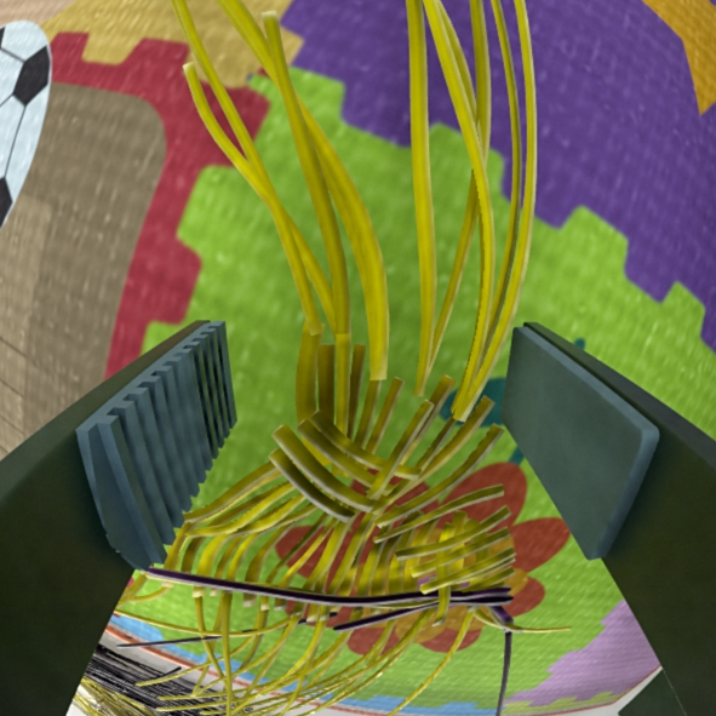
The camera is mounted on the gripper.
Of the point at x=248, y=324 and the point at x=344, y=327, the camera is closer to the point at x=344, y=327.
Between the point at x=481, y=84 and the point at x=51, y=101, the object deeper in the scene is the point at x=51, y=101.
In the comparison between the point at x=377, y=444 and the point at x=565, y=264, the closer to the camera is the point at x=377, y=444.
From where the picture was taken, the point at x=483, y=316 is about 0.07 m away.
